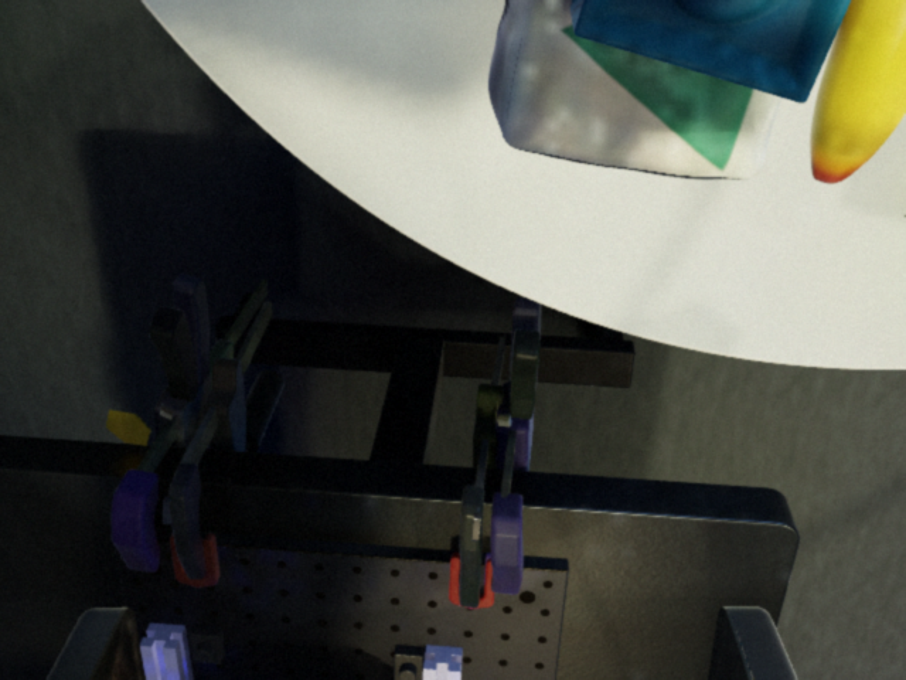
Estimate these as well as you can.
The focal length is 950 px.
Input: Would a move to the left bring the gripper in line with pixel (506, 208)? Reply YES or NO.
Output: NO
Input: Fingertips: closer than 590 millimeters to pixel (273, 31)? Reply YES or NO.
Output: YES
Input: What forward distance along the gripper's axis separates the fingertips from pixel (244, 58), in mm?
Output: 402
